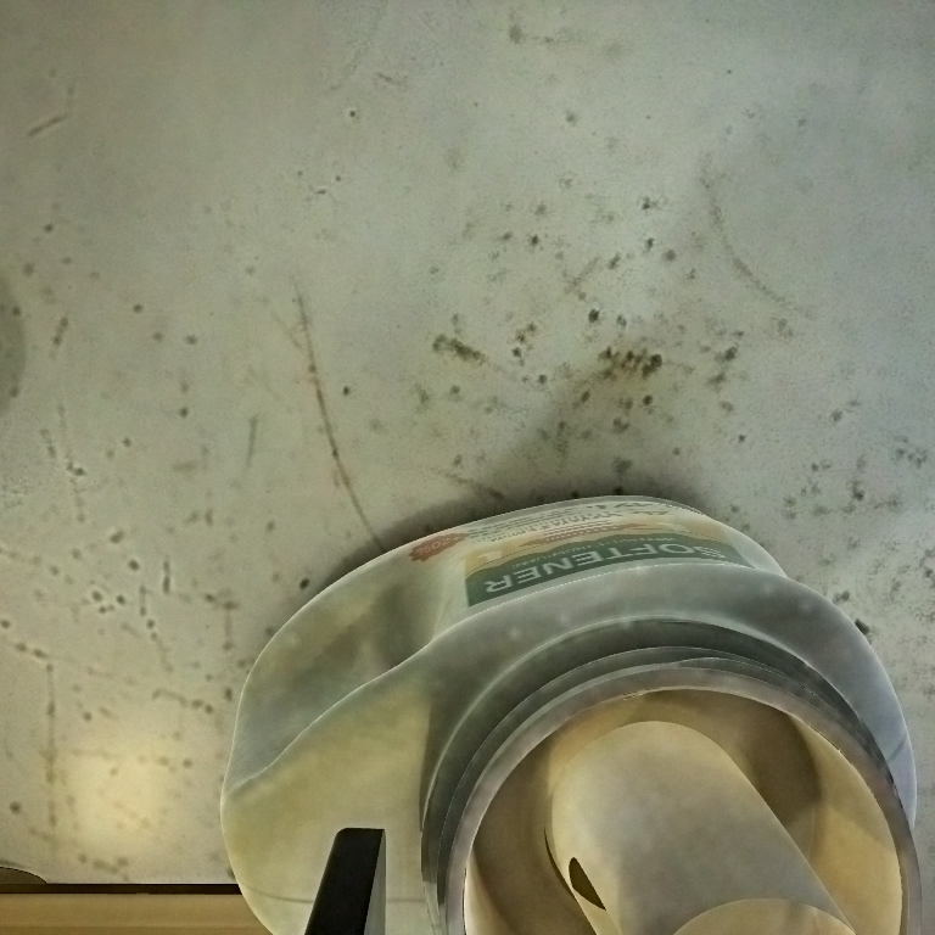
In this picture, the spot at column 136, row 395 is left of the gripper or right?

left

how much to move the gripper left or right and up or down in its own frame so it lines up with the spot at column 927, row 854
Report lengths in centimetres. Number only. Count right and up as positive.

(11.6, -7.9)

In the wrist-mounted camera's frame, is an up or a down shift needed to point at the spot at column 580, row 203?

up

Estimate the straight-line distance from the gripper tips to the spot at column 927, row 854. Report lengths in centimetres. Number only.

22.1

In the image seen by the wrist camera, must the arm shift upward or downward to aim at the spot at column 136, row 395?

up

